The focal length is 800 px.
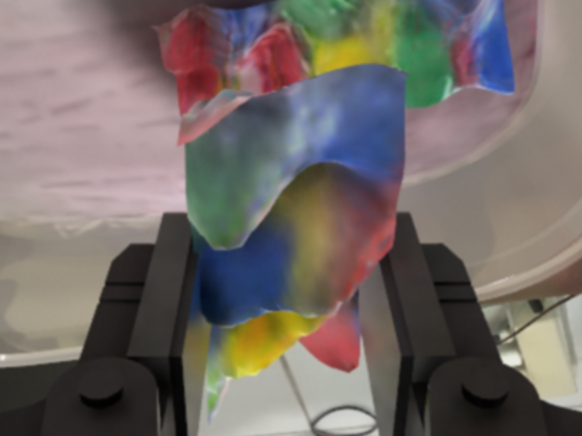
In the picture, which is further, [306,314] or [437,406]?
[306,314]

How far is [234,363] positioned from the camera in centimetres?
13.9

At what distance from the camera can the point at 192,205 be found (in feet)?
0.329

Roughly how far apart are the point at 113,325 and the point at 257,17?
0.077m

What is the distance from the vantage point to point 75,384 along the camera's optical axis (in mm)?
88

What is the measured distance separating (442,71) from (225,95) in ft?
0.252

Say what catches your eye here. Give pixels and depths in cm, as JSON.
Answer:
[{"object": "coloured packet", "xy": [307, 249], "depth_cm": 11.1}]

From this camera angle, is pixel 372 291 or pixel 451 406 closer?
pixel 451 406

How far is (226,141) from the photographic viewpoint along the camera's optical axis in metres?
0.099

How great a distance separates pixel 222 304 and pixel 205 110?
3.1cm

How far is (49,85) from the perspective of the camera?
0.604ft

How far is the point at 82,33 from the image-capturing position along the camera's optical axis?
172mm

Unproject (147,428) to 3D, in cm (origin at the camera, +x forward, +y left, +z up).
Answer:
(8.3, 1.5, -2.2)

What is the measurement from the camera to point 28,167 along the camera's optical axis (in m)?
0.209

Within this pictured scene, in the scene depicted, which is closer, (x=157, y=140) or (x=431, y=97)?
(x=431, y=97)

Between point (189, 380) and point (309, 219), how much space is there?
28mm

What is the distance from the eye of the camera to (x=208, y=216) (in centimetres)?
9.7

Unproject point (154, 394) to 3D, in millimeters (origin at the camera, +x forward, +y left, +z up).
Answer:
(87, 15, -19)
